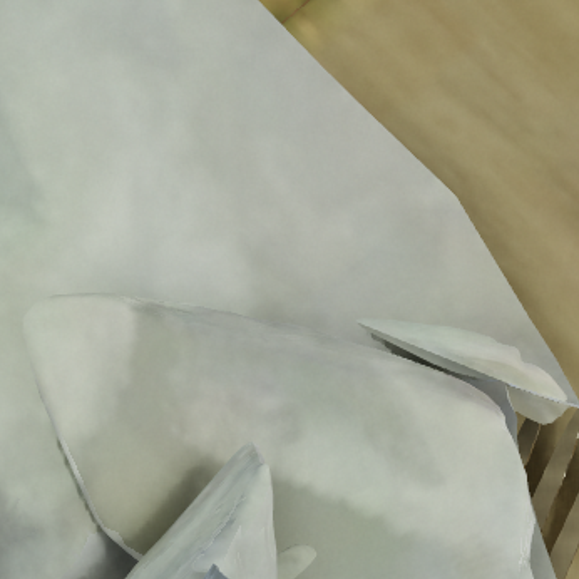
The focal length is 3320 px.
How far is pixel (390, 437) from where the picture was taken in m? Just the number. 0.490
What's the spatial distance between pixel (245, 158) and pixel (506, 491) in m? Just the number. 0.073
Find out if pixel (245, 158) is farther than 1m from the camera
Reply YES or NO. NO
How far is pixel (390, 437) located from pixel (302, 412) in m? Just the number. 0.014
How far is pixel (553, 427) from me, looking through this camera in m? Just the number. 0.544
